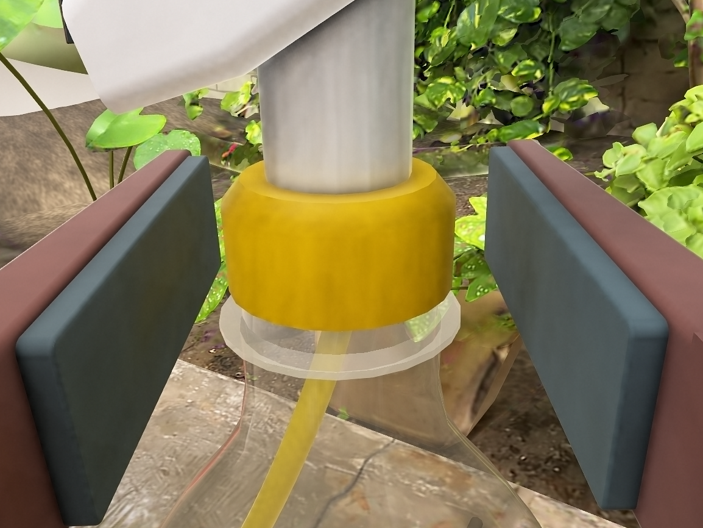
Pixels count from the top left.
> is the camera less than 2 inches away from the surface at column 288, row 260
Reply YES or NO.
NO
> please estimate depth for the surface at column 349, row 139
Estimated at 2.7 inches.
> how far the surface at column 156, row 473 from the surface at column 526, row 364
About 19.7 inches.
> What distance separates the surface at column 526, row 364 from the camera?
Close to 33.8 inches.
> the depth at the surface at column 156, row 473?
Its depth is about 22.2 inches.
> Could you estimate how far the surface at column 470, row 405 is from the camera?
Around 27.1 inches.
